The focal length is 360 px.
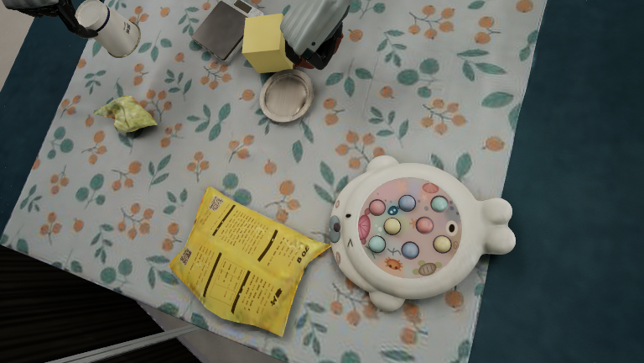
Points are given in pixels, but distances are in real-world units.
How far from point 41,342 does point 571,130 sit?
1.18 metres

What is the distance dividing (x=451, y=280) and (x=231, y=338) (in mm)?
358

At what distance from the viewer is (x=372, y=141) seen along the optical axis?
0.60 meters

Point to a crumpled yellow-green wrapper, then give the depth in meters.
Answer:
[118, 108], 0.725 meters

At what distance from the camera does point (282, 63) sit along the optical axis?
2.116ft

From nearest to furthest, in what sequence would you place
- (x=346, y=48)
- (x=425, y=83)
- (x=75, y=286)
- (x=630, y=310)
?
(x=630, y=310), (x=425, y=83), (x=346, y=48), (x=75, y=286)

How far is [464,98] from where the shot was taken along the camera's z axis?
57.8 centimetres

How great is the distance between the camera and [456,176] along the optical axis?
55.4 centimetres

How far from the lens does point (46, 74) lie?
2.729 ft

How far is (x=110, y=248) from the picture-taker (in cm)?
68.1

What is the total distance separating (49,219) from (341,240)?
2.016 ft

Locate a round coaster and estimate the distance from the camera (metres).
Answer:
[277,98], 0.657 metres

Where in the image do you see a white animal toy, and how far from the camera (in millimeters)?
[398, 249], 504 millimeters

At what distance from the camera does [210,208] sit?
61.8 centimetres

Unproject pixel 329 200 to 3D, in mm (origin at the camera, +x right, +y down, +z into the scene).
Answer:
(13, 31, 595)

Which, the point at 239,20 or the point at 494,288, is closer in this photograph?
the point at 494,288

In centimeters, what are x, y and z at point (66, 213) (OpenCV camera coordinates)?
(-51.5, 6.3, 72.6)

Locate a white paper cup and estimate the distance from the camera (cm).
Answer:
[90,12], 59.0 cm

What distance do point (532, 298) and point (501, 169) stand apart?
186 millimetres

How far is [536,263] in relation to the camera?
50.2 centimetres

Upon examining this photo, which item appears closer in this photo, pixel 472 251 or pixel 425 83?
pixel 472 251

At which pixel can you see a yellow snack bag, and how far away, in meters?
(261, 279), 0.556 meters
